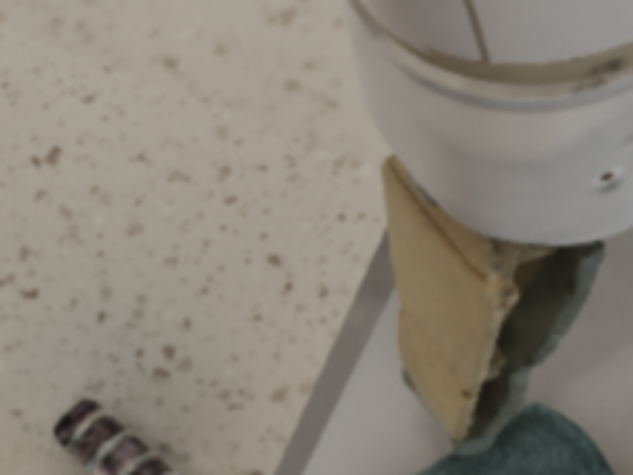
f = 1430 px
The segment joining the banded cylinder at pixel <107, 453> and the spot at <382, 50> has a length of 115 centimetres.
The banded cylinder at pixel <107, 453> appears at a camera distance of 136 centimetres.
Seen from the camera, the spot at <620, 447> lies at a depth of 44 centimetres.
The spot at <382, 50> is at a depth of 25 centimetres.
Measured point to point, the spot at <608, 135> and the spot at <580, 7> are 3 centimetres apart.
